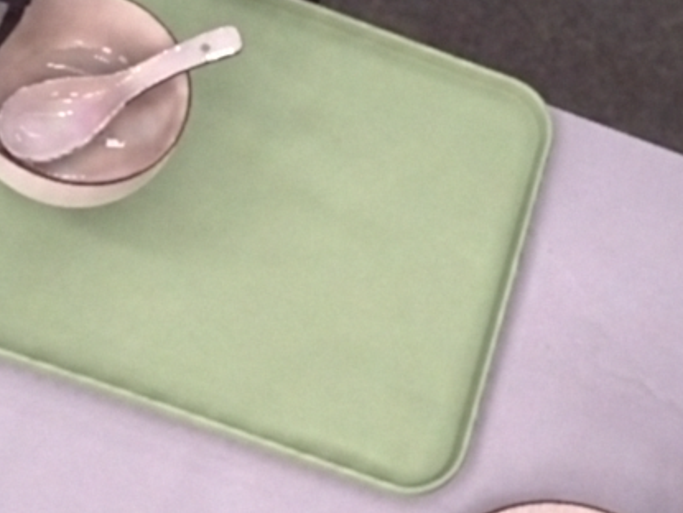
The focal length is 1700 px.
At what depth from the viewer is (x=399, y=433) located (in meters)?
0.924

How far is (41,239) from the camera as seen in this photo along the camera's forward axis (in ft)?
3.034

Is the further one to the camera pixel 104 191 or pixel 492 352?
pixel 492 352

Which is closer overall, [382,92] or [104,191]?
[104,191]

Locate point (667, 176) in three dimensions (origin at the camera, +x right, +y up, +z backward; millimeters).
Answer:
(195, 48, -1019)

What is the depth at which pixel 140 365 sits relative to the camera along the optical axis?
0.909 m

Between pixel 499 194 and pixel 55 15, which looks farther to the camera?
pixel 499 194

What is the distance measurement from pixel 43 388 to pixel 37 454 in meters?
0.036

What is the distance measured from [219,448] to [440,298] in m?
0.153

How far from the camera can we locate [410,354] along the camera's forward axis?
3.091ft

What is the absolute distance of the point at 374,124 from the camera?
0.990 m

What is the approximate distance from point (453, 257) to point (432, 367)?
68mm

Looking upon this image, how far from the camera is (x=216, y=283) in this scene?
93.5 centimetres

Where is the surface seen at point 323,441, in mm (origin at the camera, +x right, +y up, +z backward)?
(-10, -100, -913)

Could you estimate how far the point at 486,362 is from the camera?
0.939 m

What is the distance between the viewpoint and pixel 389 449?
919 mm

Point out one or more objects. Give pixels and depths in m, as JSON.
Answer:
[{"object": "white soup spoon", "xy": [45, 112], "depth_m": 0.894}]

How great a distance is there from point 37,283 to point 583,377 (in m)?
0.309
